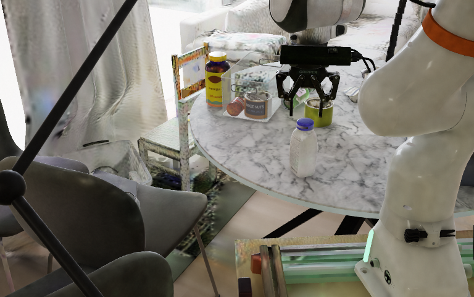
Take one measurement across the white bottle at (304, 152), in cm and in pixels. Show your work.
Physical span ≈ 7.0 cm
Edges: (289, 152), (317, 153)
Span in pixels = √((317 − 289)² + (153 − 152)²) = 28 px
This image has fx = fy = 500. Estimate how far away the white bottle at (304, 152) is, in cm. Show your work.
Distance = focal length × physical span / span in pixels = 500 × 7.0 / 28 = 125.0 cm
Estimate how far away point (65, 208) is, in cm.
120.0
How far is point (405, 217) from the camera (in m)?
0.800
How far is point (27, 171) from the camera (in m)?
1.169
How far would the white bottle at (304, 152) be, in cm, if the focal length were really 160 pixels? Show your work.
Distance = focal length × physical span / span in pixels = 160 × 7.0 / 28 = 40.0 cm
